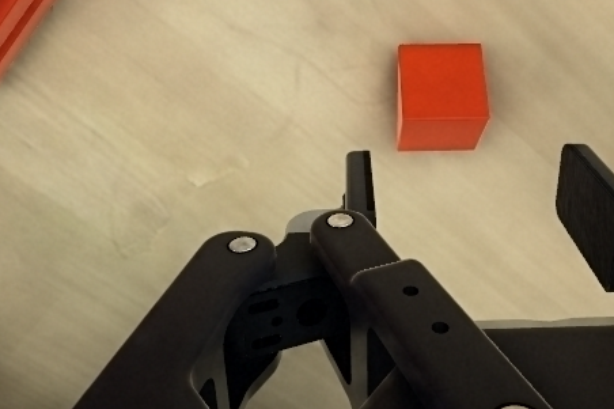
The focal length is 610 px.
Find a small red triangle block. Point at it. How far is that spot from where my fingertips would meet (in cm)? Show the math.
Where the fingertips would meet: pixel (462, 173), depth ≈ 17.0 cm
Small red triangle block: pixel (443, 91), depth ≈ 20.8 cm
Forward = object depth - fingertip depth = 20.8 - 17.0 = 3.8 cm
Right of the fingertips ≈ -0.1 cm
Down from the fingertips ≈ -2.5 cm
Straight-line distance = √(forward² + right² + down²) = √(3.8² + (-0.1)² + (-2.5)²) = 4.5 cm
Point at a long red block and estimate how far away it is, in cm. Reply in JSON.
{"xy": [33, 21], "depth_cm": 19.9}
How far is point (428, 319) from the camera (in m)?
0.09
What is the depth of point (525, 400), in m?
0.07
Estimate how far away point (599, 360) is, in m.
0.09
